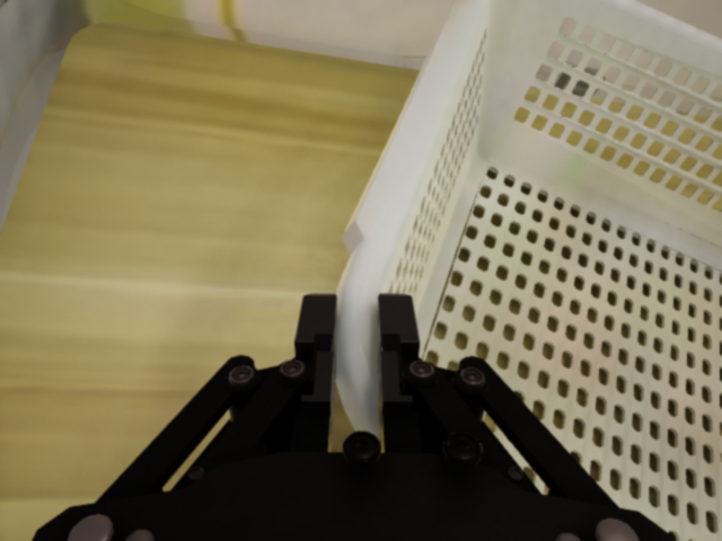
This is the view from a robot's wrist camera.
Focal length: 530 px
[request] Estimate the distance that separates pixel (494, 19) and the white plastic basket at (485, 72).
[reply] 2.6 centimeters
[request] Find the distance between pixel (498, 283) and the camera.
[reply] 26.8 centimeters
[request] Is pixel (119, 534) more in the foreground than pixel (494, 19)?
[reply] yep
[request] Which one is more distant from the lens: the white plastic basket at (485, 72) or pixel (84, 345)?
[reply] the white plastic basket at (485, 72)
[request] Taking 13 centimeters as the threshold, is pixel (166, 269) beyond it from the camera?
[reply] yep
